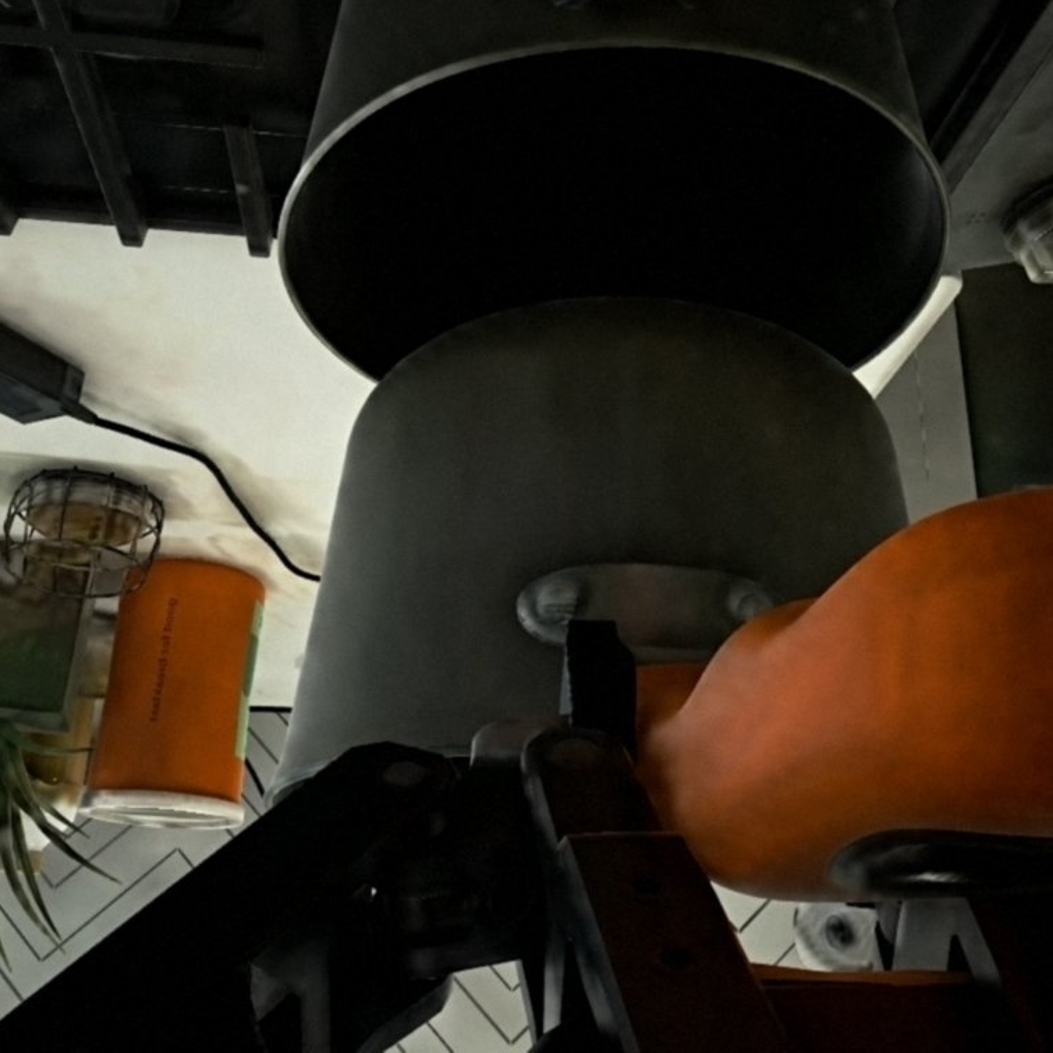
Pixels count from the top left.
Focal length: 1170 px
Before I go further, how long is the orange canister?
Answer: 0.25 metres
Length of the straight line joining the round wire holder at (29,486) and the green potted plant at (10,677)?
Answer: 0.19 metres
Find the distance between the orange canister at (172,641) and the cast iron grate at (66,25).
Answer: 0.67 metres
